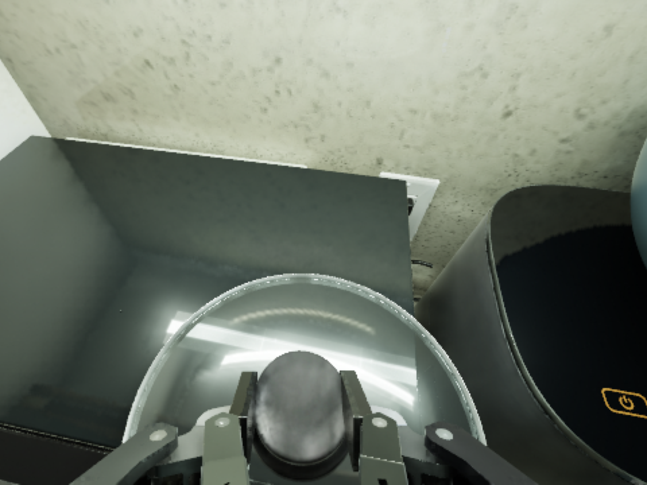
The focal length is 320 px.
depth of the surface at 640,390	23 cm.
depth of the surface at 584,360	24 cm.
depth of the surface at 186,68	33 cm.
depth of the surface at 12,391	19 cm.
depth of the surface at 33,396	19 cm.
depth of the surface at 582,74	30 cm.
